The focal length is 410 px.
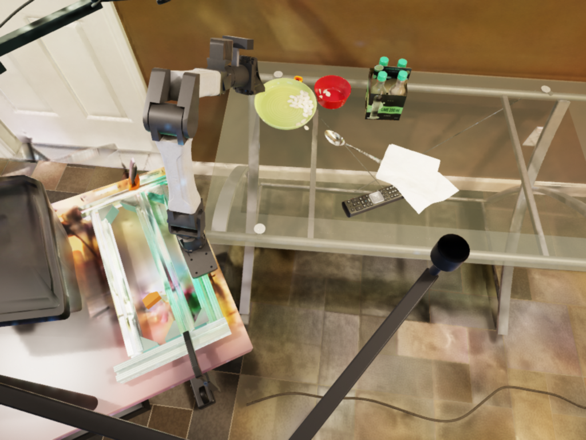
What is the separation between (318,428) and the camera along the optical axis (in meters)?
0.48

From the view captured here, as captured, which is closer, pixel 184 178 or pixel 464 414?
pixel 184 178

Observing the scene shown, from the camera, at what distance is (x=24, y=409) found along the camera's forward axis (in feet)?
1.70

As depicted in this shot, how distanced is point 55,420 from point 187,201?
513 millimetres

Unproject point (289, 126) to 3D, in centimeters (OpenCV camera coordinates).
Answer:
(-1.1, -27.2, 119.5)

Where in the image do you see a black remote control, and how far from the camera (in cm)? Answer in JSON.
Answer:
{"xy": [391, 191], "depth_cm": 115.1}

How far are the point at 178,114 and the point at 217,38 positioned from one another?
1.198 feet

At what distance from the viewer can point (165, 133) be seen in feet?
2.66

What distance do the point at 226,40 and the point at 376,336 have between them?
2.708 ft

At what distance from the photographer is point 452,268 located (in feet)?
1.69

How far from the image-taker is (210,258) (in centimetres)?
105.8

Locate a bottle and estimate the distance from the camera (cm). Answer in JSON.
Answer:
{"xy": [379, 87], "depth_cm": 120.7}

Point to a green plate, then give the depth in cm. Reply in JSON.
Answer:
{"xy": [278, 112], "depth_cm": 121.5}

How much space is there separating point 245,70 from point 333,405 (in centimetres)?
90.4

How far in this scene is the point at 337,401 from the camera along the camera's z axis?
0.50 m

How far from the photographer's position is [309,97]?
1239 millimetres

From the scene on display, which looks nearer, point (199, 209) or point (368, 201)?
point (199, 209)

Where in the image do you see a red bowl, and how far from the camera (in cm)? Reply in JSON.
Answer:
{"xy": [333, 84], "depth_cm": 135.9}

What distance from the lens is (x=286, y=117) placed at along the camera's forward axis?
3.965ft

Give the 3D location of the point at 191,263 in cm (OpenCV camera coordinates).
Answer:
(-26.1, 11.3, 105.0)

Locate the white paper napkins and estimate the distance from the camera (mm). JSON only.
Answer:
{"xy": [414, 165], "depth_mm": 1224}

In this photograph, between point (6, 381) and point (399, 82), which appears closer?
point (6, 381)
